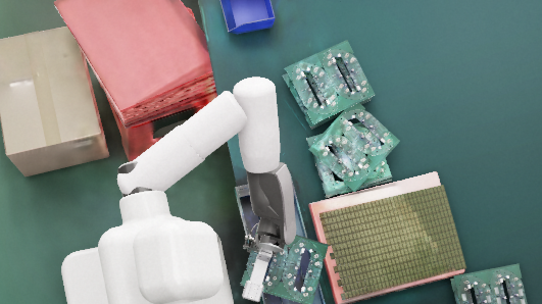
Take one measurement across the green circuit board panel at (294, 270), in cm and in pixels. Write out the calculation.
Actual size ≈ 17.2 cm
Opposite edges: (286, 298), (304, 236)
Size in pixels = √((304 − 286)² + (298 − 236)²) = 65 px
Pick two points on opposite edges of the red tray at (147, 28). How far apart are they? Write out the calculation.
Actual size ≈ 33.7 cm
Opposite edges: (91, 64), (184, 6)
Size in pixels = √((184 − 91)² + (64 − 6)²) = 110 px
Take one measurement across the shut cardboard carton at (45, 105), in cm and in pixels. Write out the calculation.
Actual size ≈ 46.8 cm
Opposite edges: (28, 32), (60, 168)
Size in pixels = √((60 − 28)² + (168 − 32)²) = 140 px
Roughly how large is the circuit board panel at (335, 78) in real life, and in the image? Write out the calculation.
Actual size ≈ 19.1 cm
Opposite edges: (300, 96), (360, 66)
Size in pixels = √((360 − 300)² + (96 − 66)²) = 67 px
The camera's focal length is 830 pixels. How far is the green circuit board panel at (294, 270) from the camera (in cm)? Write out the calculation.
Distance = focal length × actual size / size in pixels = 830 × 17.2 / 65 = 219.6 cm
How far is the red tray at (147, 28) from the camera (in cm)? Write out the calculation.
Distance = focal length × actual size / size in pixels = 830 × 33.7 / 110 = 254.3 cm
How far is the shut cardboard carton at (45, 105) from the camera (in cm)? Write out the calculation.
Distance = focal length × actual size / size in pixels = 830 × 46.8 / 140 = 277.5 cm
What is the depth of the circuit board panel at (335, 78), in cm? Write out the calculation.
Distance = focal length × actual size / size in pixels = 830 × 19.1 / 67 = 236.6 cm
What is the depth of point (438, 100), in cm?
236.7
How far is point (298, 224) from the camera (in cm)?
226.6
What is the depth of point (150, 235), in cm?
150.8
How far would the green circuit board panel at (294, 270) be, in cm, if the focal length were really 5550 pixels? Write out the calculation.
Distance = focal length × actual size / size in pixels = 5550 × 17.2 / 65 = 1468.6 cm
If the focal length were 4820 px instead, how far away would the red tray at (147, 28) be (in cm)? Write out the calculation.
Distance = focal length × actual size / size in pixels = 4820 × 33.7 / 110 = 1476.7 cm
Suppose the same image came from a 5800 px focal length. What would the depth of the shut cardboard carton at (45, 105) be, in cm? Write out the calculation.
Distance = focal length × actual size / size in pixels = 5800 × 46.8 / 140 = 1938.9 cm
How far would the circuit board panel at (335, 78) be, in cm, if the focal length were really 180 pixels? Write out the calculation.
Distance = focal length × actual size / size in pixels = 180 × 19.1 / 67 = 51.3 cm
